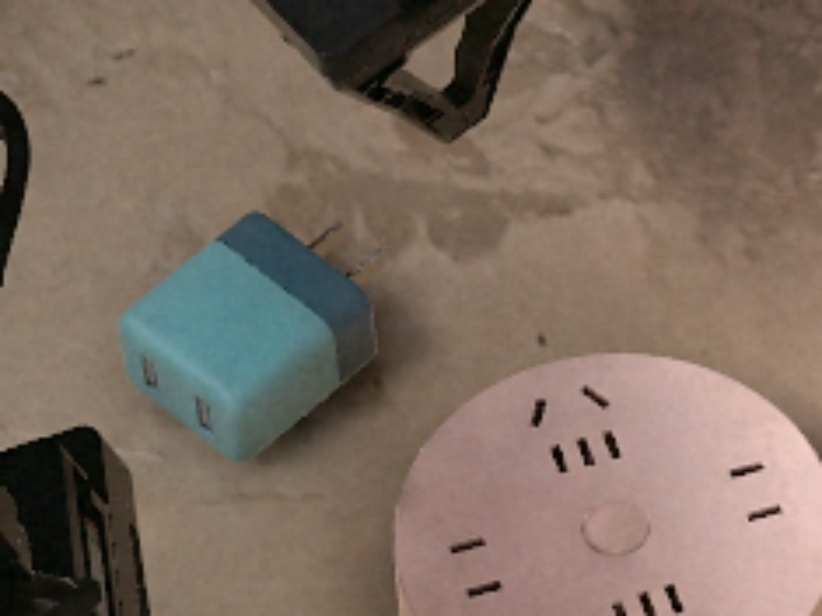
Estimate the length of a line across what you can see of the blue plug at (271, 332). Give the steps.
Actual size ≈ 4.5 cm
Edge pixels: (201, 248), (324, 396)
Size in pixels = sqrt((324 - 201)^2 + (396 - 248)^2) = 192 px
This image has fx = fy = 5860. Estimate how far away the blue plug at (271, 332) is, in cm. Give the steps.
Distance = focal length * actual size / size in pixels = 5860 * 4.5 / 192 = 137.3 cm
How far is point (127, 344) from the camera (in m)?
1.364
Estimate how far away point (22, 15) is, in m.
1.440
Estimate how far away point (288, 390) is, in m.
1.360
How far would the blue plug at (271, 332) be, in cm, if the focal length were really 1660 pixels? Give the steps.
Distance = focal length * actual size / size in pixels = 1660 * 4.5 / 192 = 38.9 cm
